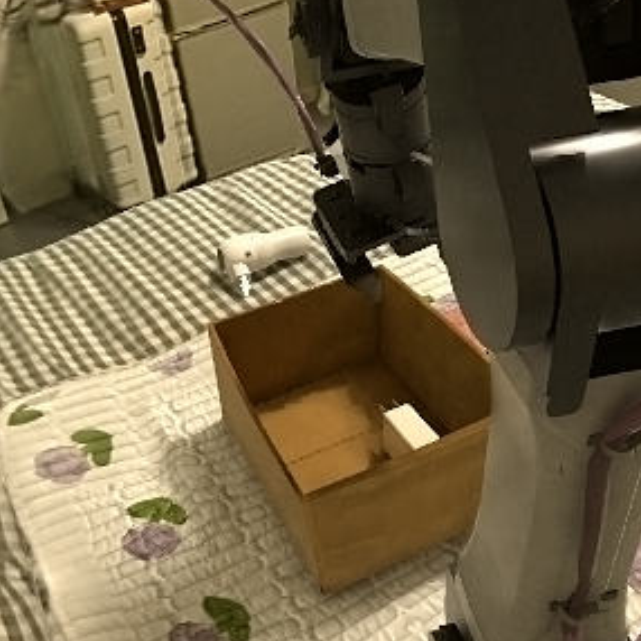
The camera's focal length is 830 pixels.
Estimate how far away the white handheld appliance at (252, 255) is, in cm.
98.6
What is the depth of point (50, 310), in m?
0.96
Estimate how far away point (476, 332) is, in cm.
25.2
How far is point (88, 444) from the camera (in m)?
0.77
